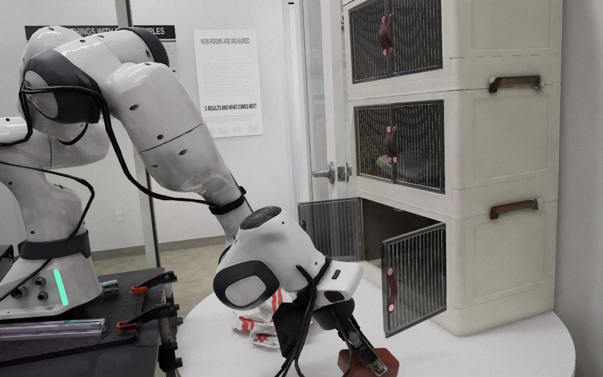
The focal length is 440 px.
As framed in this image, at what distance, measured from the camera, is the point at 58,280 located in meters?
0.880

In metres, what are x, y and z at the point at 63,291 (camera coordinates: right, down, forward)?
(-0.477, 0.206, 0.886)

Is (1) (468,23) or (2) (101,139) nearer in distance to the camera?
(1) (468,23)

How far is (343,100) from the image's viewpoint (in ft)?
5.448

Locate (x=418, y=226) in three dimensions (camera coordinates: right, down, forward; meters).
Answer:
(0.387, 0.125, 1.454)

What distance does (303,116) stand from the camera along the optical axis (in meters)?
2.436

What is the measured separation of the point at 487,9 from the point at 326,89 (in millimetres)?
923

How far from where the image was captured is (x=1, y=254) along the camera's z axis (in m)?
0.528

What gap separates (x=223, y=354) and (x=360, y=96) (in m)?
0.752

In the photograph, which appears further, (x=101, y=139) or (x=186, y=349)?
(x=186, y=349)

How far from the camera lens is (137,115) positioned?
23.75 inches

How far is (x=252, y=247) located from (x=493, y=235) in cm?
57.4

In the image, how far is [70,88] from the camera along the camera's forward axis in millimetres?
576

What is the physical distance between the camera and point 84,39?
0.636 meters

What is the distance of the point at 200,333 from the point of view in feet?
3.478

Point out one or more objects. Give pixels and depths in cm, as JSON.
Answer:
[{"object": "door", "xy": [330, 174], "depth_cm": 174.9}, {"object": "cream cabinet", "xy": [437, 275], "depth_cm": 97.1}]

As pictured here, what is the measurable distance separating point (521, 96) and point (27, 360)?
110.2 cm

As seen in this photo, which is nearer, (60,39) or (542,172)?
(60,39)
